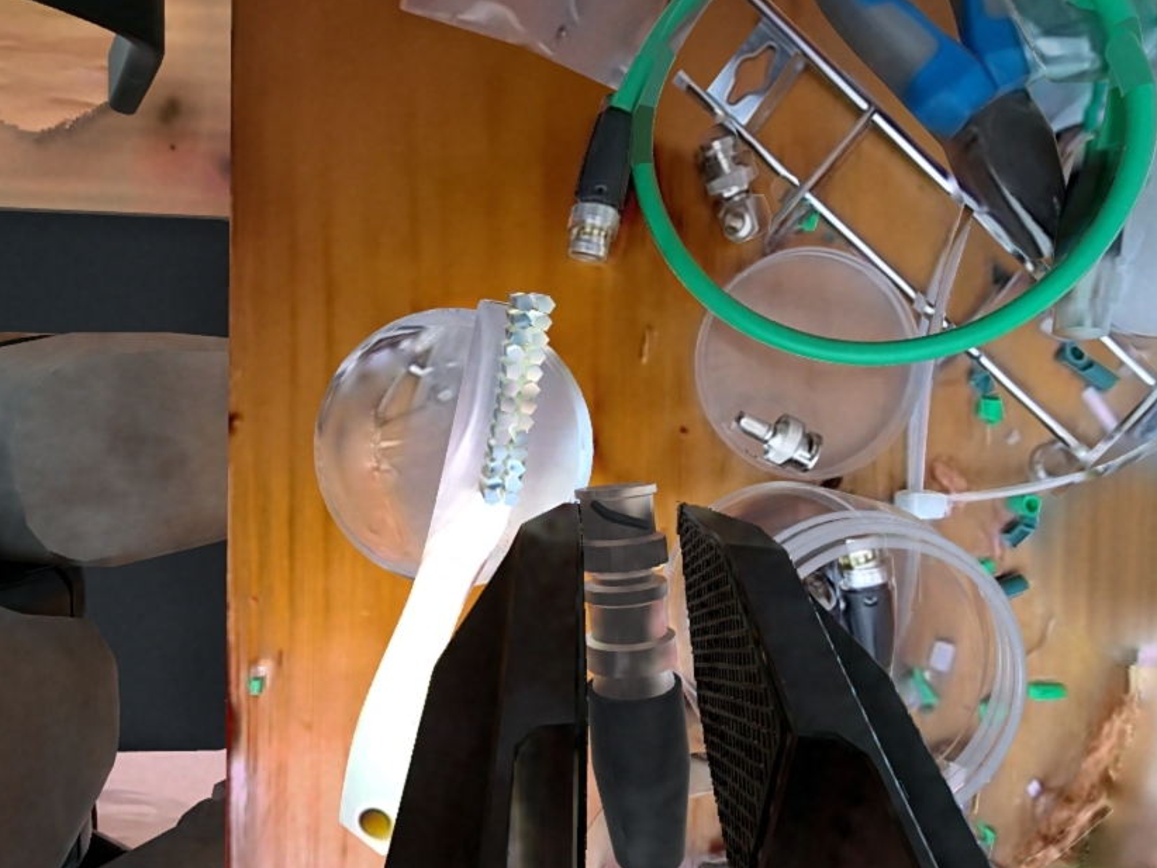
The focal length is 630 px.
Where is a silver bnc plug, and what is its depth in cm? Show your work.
Position in the image: (804, 442)
Edge pixels: (735, 416), (817, 457)
Size in the image = √((817 − 735)² + (457 − 416)²) = 92 px
Actual size ≈ 2.4 cm
Distance from the camera = focal length × actual size / size in the image = 630 × 2.4 / 92 = 16.4 cm
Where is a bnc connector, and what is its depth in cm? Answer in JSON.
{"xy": [627, 766], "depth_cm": 9.3}
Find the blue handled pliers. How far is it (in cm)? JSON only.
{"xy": [985, 130], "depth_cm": 16.5}
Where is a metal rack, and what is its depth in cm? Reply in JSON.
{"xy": [750, 66], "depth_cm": 18.0}
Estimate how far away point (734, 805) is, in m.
0.065
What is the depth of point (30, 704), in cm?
21.7
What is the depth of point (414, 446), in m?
0.175
